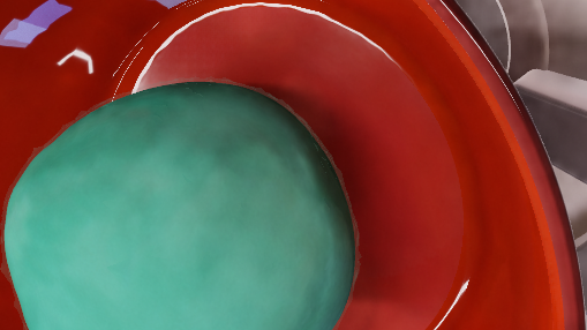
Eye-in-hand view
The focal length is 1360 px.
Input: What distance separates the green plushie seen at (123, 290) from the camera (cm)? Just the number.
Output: 23.6
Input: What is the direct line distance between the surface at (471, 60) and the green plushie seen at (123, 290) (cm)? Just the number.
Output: 7.6
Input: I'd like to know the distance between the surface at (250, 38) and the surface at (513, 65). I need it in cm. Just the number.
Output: 5.3
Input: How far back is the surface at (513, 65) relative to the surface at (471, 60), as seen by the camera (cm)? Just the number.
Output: 6.9
